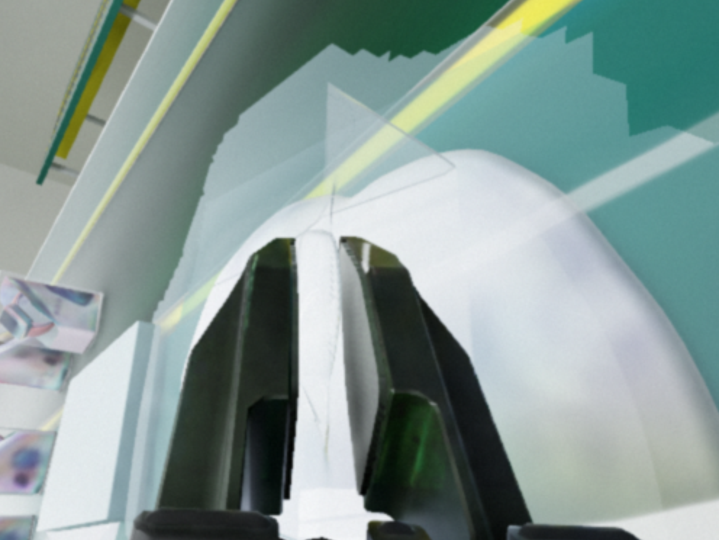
[request] Check: the white box at (71, 502) nearer than 60 cm to camera? (Y/N)
[reply] Y
[request] Check: the surface at (76, 217) nearer than 40 cm to camera? (Y/N)
[reply] N
[request] Check: the surface at (155, 263) nearer than 20 cm to camera? (Y/N)
[reply] N
[request] Check: the surface at (83, 410) nearer than 20 cm to camera? (Y/N)
[reply] N
[request] Check: the surface at (96, 209) nearer than 200 cm to camera? (Y/N)
[reply] Y
[request] Check: the surface at (151, 206) nearer than 24 cm to camera? (Y/N)
[reply] N
